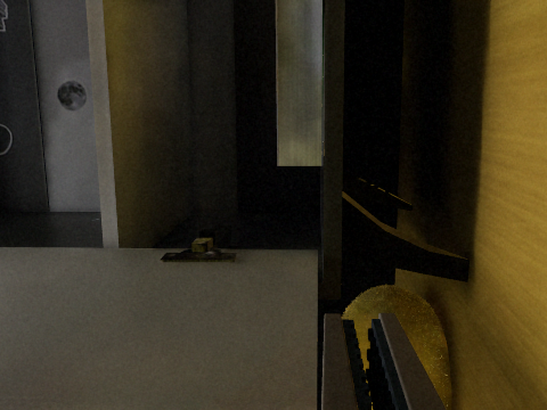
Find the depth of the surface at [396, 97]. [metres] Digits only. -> 0.873
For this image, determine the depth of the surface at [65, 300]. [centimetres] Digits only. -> 33.5
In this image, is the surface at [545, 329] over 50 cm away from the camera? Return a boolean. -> False
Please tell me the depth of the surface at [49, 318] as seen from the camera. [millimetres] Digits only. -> 307
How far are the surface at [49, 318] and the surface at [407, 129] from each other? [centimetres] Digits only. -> 55.7
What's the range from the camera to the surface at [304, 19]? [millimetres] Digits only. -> 430
